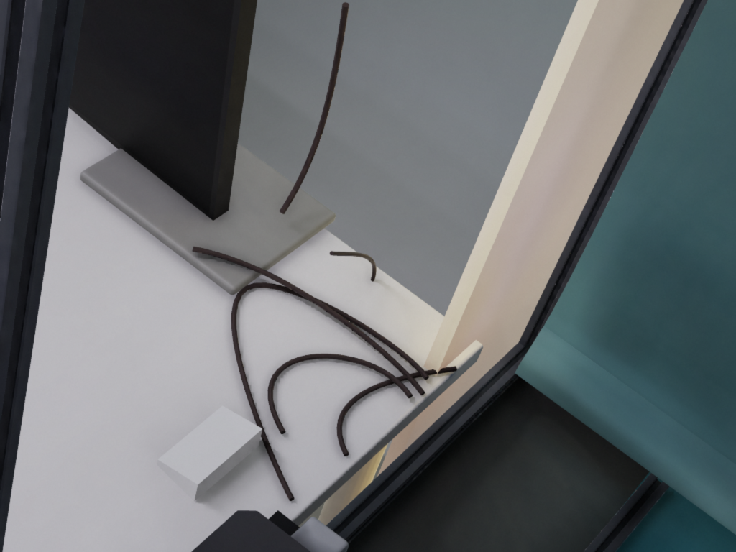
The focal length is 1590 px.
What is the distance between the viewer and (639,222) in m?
1.329

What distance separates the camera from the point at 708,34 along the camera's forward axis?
1.204m

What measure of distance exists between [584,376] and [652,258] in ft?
0.473

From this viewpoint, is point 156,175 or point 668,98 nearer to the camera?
point 668,98

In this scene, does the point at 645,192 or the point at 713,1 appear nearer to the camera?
the point at 713,1

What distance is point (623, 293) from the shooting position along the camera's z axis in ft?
4.508

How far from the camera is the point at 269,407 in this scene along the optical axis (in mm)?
1404

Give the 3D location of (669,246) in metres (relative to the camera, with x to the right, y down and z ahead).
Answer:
(0.250, -0.025, 1.322)

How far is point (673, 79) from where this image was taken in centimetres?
124.2

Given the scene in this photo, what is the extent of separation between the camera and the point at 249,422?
4.471 ft

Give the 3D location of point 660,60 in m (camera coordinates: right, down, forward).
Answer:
(0.230, -0.169, 1.251)

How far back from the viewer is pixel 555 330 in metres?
1.430

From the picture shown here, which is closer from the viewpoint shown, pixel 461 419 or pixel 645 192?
pixel 645 192

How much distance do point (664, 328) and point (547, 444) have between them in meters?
0.160

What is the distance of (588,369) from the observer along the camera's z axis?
142.3cm

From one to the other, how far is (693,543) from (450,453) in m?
0.228

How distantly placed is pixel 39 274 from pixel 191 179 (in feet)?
3.102

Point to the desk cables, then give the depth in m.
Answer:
(286, 491), 1.346 m
